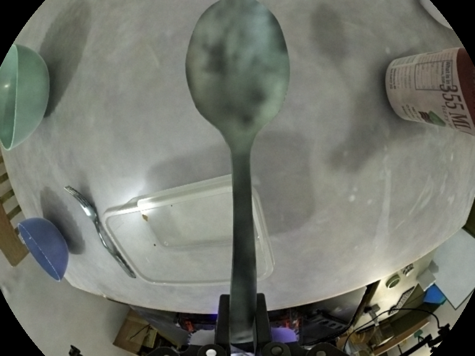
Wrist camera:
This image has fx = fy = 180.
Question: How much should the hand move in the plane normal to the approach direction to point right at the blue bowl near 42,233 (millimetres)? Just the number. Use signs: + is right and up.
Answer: -359, -34

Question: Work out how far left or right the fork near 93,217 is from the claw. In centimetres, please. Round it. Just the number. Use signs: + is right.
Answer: -22

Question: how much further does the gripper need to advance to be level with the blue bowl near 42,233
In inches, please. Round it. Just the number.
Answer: 3

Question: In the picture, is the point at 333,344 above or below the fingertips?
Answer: below

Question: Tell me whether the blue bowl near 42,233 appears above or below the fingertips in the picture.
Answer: above

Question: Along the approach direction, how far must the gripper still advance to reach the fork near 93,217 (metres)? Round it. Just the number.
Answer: 0.11

